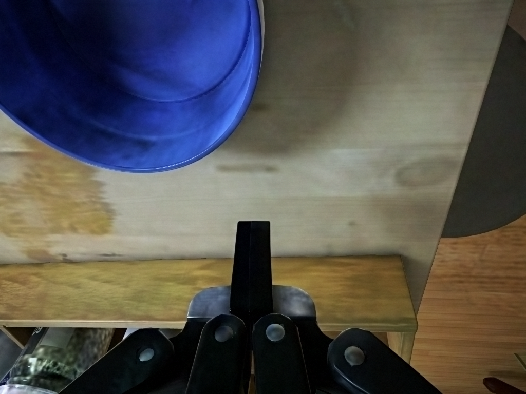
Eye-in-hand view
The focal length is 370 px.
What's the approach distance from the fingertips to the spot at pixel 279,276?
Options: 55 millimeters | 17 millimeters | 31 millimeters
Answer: 55 millimeters
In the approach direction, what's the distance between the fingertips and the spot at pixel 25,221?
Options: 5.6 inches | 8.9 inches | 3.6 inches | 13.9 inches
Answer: 3.6 inches
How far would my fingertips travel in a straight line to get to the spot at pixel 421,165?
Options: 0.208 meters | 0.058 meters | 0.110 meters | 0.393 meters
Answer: 0.110 meters
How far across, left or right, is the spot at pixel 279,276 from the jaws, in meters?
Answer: 0.014 meters right
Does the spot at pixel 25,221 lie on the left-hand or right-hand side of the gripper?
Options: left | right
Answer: left
